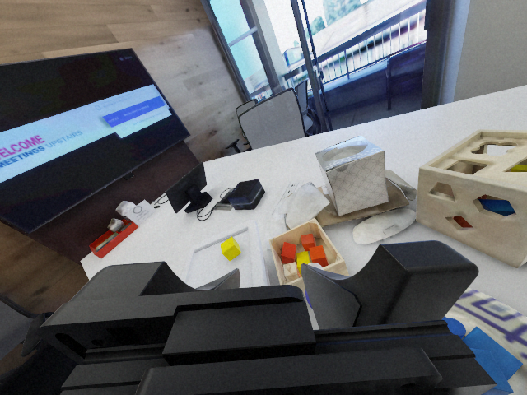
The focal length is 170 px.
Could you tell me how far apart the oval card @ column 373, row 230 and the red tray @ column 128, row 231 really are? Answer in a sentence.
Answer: The red tray @ column 128, row 231 lies at a distance from the oval card @ column 373, row 230 of about 1331 mm.
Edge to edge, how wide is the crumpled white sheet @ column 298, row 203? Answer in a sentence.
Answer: The crumpled white sheet @ column 298, row 203 is roughly 124 mm across.
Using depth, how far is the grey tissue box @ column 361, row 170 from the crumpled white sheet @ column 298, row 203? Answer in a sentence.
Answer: A straight line from the grey tissue box @ column 361, row 170 to the crumpled white sheet @ column 298, row 203 would be 182 mm long.
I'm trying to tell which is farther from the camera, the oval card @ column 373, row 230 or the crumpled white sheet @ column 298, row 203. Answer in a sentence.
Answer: When the oval card @ column 373, row 230 and the crumpled white sheet @ column 298, row 203 are compared by camera distance, the farther is the crumpled white sheet.
